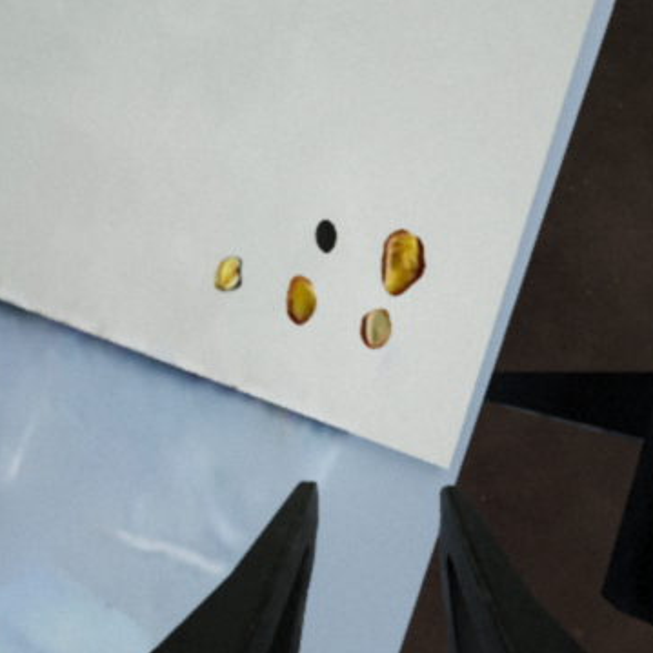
1. How far forward, along the gripper's axis, is pixel (277, 168) from the tips of the jaws?
Pixel (277, 168): 15.2cm.
2. Relative distance to fingertips: is the fallen leaf @ (375, 326) or pixel (344, 28) closer?
The fallen leaf @ (375, 326) — that one's closer.
3. Gripper frame: pixel (122, 100)'s up/down offset from the tool axis?
That's 11.7cm up, gripper frame.
4. Moving forward 37cm along where it's aimed, does the hand stay short of pixel (122, 100)? Write 1 for yes and 0 for no.
0
5. Relative to the gripper, how far over to the left or right is pixel (122, 100)?
Looks like 16.1cm to the left.
6. In the image from the wrist camera, what shift lines the gripper up on pixel (277, 168)?
Shift 6.3cm to the left and 8.0cm up.
